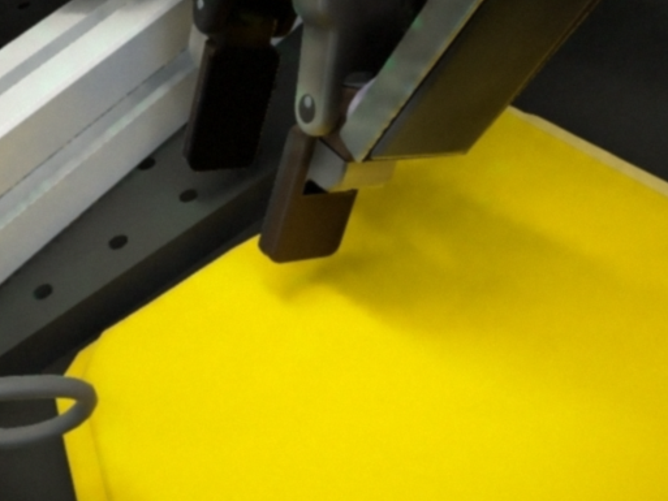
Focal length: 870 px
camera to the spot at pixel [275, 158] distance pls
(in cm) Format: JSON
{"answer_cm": 26.8}
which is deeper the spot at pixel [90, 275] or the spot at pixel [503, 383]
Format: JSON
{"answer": "spot at pixel [90, 275]"}
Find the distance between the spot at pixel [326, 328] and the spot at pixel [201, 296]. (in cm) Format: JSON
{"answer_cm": 3.9}
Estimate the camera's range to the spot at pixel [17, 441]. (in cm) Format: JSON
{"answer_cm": 18.2}
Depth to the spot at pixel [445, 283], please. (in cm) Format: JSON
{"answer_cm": 22.4}
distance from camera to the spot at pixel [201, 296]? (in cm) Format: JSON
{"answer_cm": 23.8}
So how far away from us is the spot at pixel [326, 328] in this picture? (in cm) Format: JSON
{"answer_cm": 22.1}
